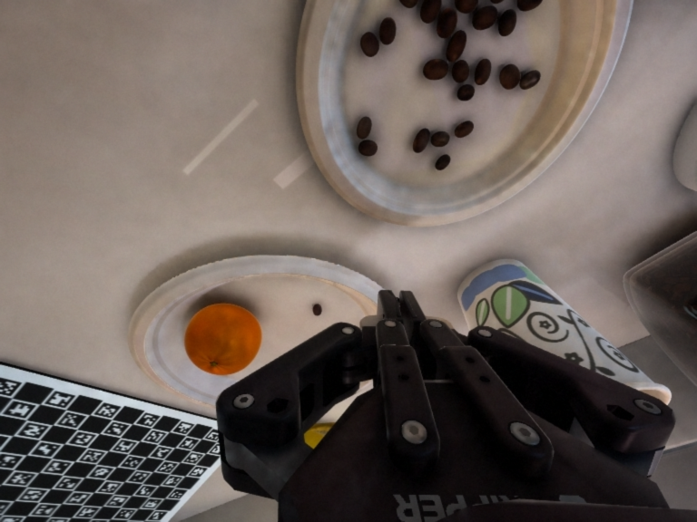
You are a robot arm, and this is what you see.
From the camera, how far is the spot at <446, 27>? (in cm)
Depth: 13.2cm.
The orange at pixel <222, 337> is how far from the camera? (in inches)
It's about 8.0in away.
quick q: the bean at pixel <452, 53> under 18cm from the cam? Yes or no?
Yes
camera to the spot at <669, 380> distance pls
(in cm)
It's roughly 33.1cm from the lens.
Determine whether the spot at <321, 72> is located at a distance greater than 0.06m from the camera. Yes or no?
Yes
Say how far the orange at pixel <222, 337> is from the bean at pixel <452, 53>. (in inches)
Approximately 8.2in.
